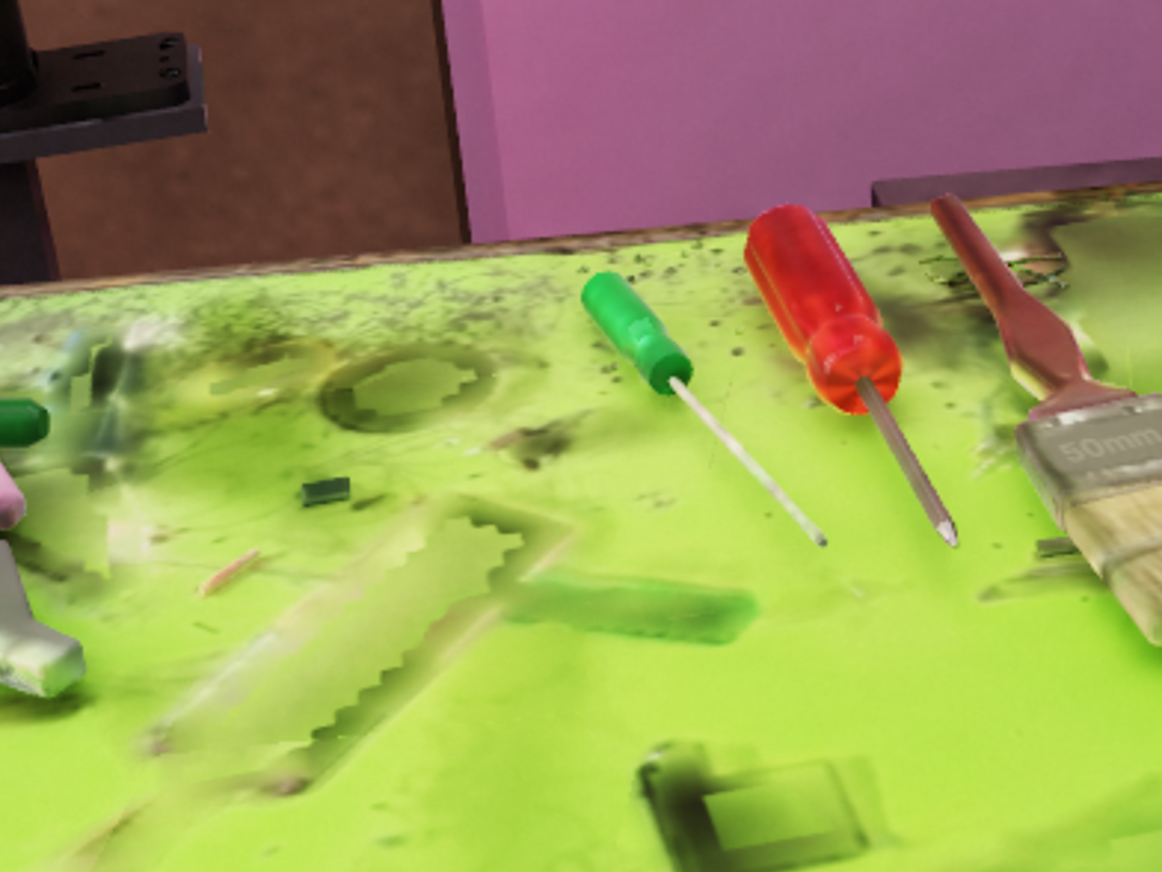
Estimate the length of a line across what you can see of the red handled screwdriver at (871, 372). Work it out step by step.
Real size ≈ 2.8 cm
Edge pixels: (824, 400), (900, 357)
Size in pixels = √((900 - 824)² + (400 - 357)²) = 87 px
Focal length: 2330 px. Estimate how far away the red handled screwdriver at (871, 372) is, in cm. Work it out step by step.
Depth = focal length × real size / size in pixels = 2330 × 2.8 / 87 = 75.0 cm
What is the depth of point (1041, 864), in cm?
55.8
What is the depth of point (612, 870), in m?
0.572
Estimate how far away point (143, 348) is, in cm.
84.3
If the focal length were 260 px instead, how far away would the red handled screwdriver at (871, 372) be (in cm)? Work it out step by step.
Depth = focal length × real size / size in pixels = 260 × 2.8 / 87 = 8.4 cm
